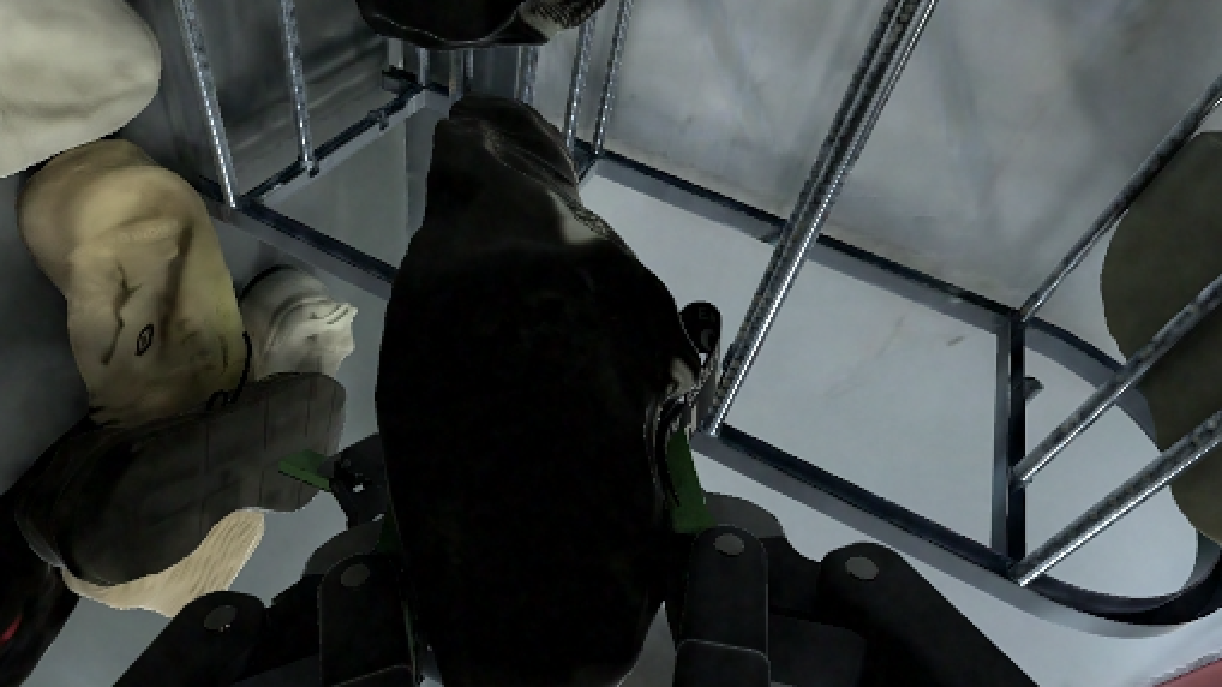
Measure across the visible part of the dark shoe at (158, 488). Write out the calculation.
True size ≈ 23.0 cm
Opposite edges: (43, 559), (335, 381)
Size in the image = √((335 − 43)² + (559 − 381)²) = 342 px
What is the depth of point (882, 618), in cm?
9.7
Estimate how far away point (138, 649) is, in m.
0.605
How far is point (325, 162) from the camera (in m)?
0.495
